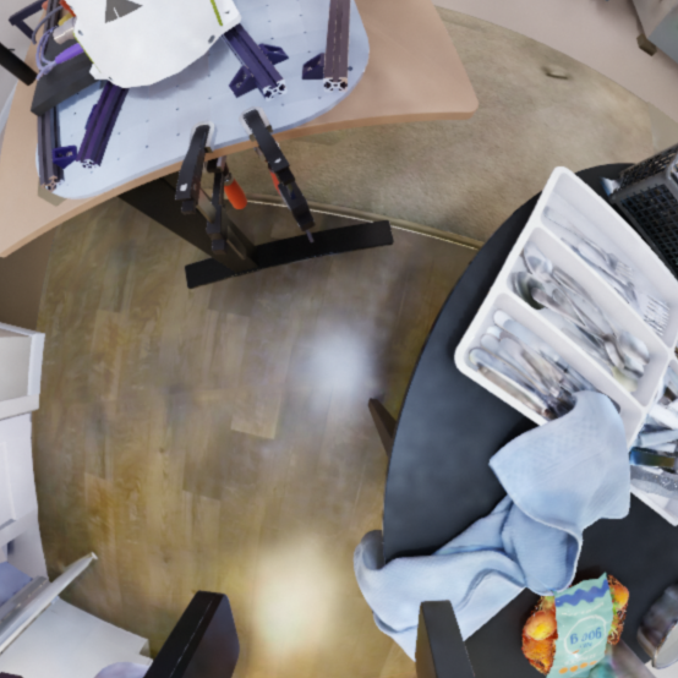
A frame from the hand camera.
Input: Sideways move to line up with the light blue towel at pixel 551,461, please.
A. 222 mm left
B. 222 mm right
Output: B.
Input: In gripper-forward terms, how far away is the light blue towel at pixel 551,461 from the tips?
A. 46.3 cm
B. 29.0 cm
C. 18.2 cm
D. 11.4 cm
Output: B.
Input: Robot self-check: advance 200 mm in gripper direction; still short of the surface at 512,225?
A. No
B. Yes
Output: B.
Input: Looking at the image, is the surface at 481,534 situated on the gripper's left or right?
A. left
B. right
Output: B.
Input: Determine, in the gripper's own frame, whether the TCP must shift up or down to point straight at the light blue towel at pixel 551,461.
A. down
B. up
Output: A.
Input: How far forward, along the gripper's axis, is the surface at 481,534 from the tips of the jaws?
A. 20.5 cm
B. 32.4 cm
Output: B.
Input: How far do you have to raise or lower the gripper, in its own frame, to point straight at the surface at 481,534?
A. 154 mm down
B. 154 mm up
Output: A.
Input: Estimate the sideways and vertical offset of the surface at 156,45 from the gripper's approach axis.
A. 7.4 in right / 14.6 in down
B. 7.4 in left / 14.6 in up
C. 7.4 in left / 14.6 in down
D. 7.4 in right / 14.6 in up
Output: B.
